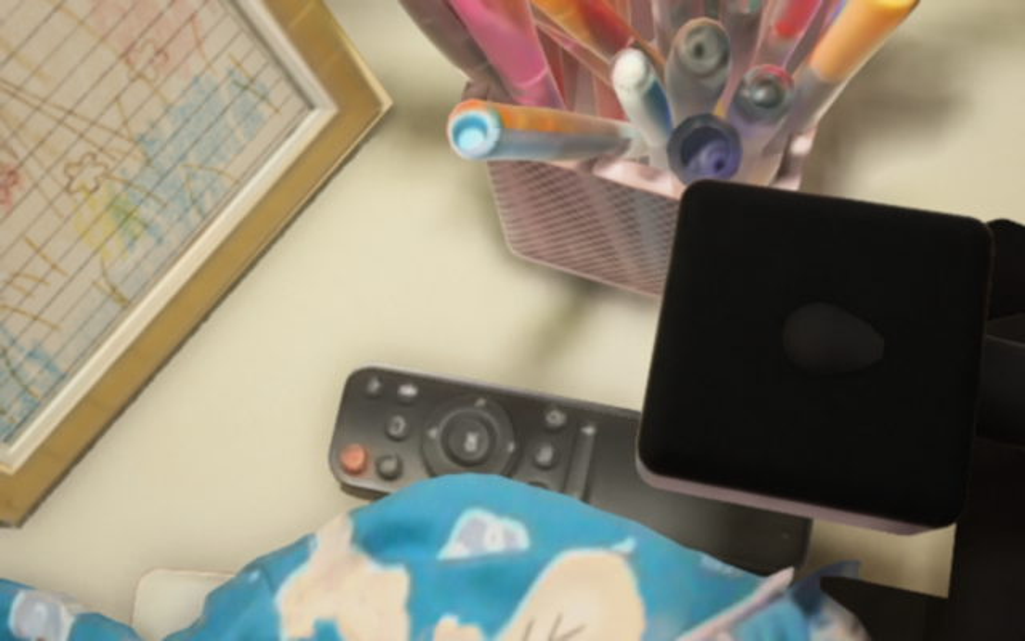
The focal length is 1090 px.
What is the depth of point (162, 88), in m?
0.29
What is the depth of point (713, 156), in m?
0.20
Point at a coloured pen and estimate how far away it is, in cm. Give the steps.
Location: (553, 138)
Edges: (547, 161), (548, 107)
Apparent size = √((548 - 547)² + (161 - 107)²) = 54 px
Physical size ≈ 1.1 cm
Distance = focal length × physical size / apparent size = 1090 × 1.1 / 54 = 22.2 cm
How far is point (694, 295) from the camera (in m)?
0.14
